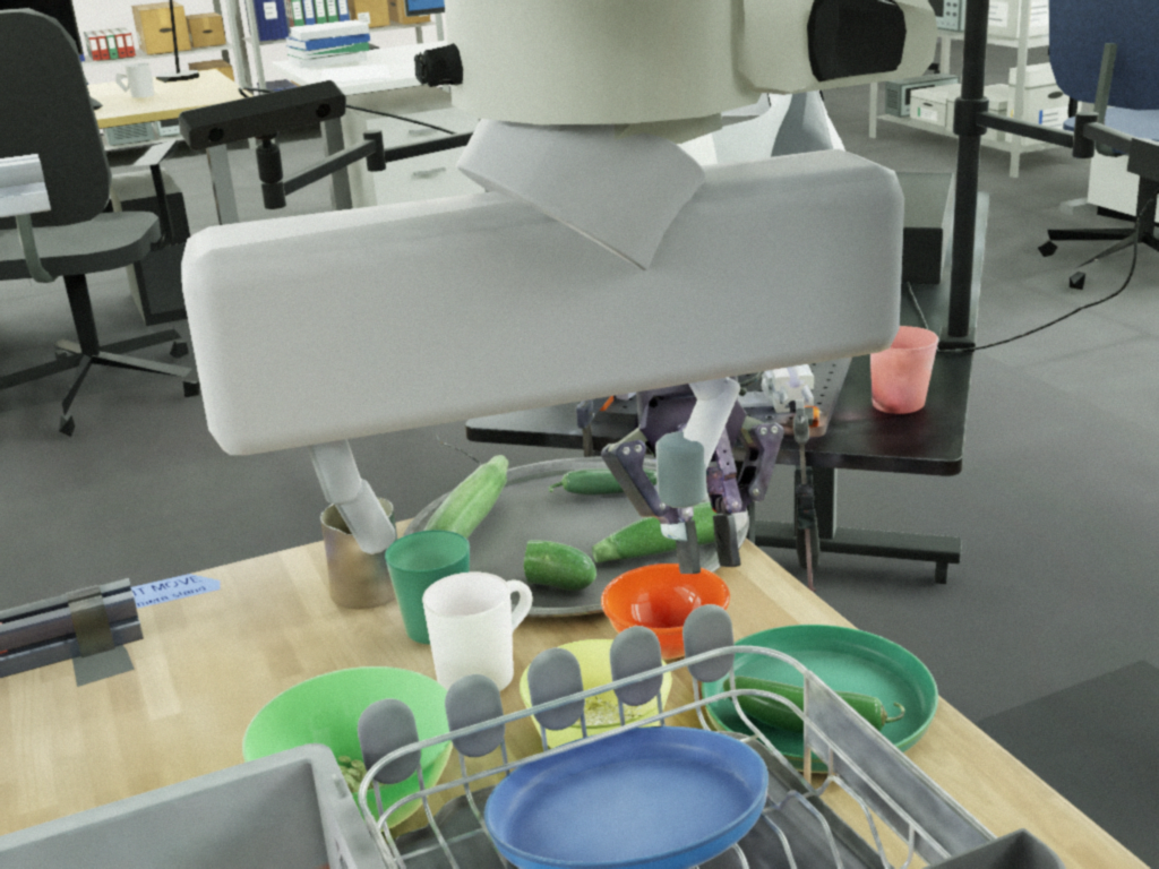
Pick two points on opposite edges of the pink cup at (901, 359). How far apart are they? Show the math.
Actual span ~ 11.0 cm
Edge pixels: (890, 412), (908, 327)
Span in the image = sqrt((908 - 890)**2 + (412 - 327)**2) = 87 px
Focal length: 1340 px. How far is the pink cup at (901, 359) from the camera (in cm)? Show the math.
Distance = focal length * actual span / span in the image = 1340 * 11.0 / 87 = 169.4 cm
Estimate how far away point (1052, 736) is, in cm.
222.9
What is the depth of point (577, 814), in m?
0.889
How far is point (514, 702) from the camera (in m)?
1.122
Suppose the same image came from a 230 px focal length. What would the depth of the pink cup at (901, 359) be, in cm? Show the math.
Distance = focal length * actual span / span in the image = 230 * 11.0 / 87 = 29.1 cm
